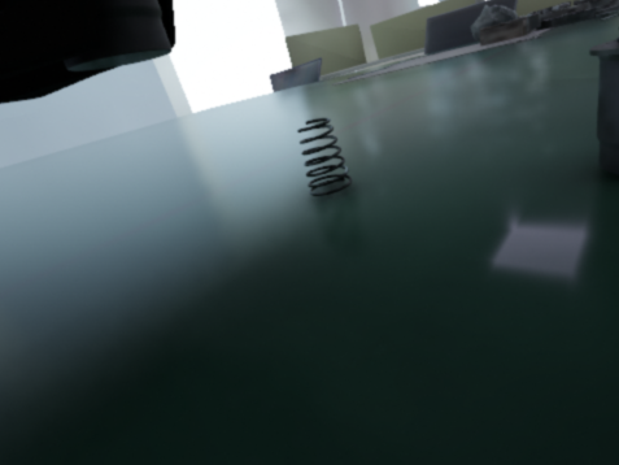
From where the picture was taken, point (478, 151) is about 14.5cm away.
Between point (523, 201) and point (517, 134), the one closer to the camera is point (523, 201).
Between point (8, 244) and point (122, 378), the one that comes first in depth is point (122, 378).
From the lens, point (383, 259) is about 8.9cm away.
